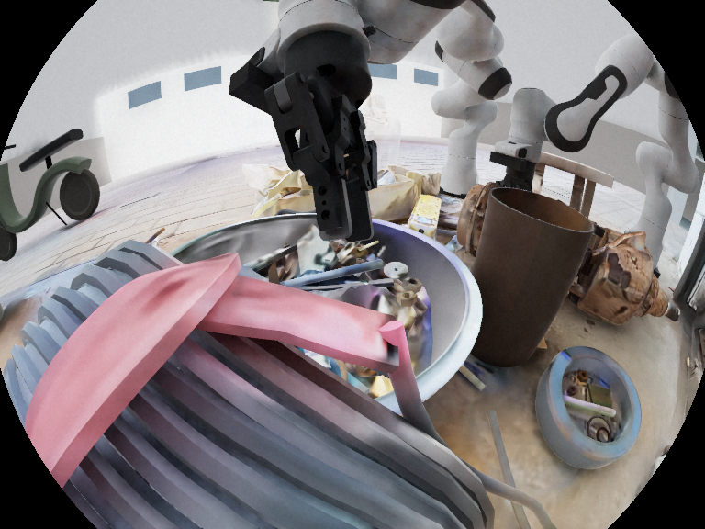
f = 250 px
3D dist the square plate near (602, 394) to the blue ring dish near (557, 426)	11.4 cm
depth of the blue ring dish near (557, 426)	15.2 cm
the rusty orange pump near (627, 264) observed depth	22.4 cm
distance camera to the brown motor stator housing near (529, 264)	19.5 cm
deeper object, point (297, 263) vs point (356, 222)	point (297, 263)
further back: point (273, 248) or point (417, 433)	point (273, 248)
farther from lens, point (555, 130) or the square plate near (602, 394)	point (555, 130)
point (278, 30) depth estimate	15.2 cm
